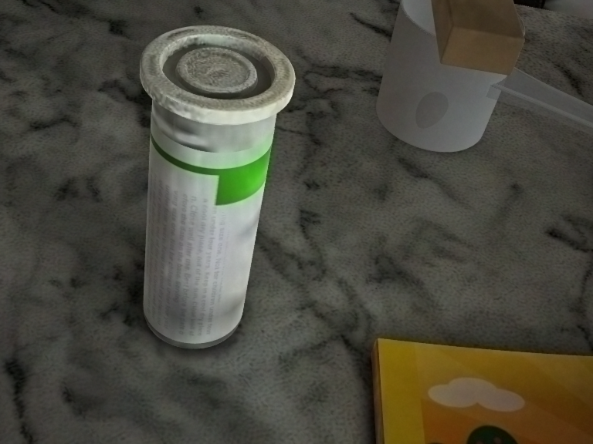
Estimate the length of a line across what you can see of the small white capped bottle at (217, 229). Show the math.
Real size ≈ 2.8 cm
Opposite edges: (146, 220), (256, 234)
Size in pixels = √((256 - 146)² + (234 - 220)²) = 111 px
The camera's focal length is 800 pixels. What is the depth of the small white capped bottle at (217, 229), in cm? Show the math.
Distance from the camera = focal length × real size / size in pixels = 800 × 2.8 / 111 = 20.2 cm
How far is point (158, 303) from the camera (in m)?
0.215
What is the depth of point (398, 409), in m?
0.211
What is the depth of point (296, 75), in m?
0.335
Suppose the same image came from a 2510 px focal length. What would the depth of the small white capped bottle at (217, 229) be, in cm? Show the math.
Distance from the camera = focal length × real size / size in pixels = 2510 × 2.8 / 111 = 63.3 cm
